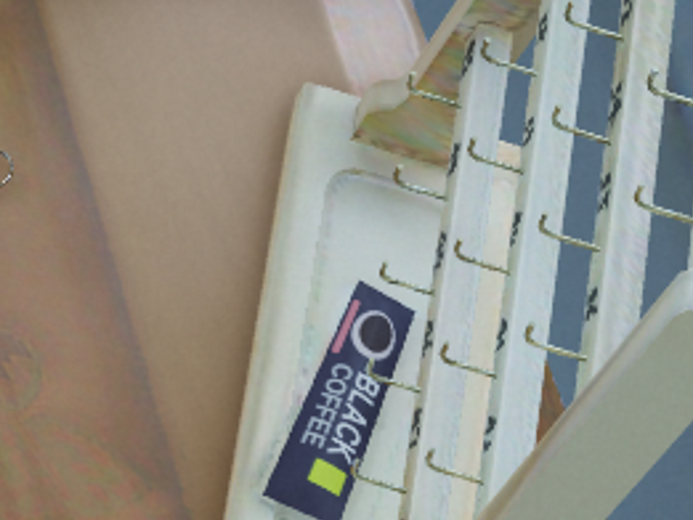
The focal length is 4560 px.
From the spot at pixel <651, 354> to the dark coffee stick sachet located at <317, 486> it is 36 cm.
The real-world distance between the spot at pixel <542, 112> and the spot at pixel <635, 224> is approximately 13 cm.
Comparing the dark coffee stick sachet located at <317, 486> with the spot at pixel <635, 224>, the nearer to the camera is the spot at pixel <635, 224>.
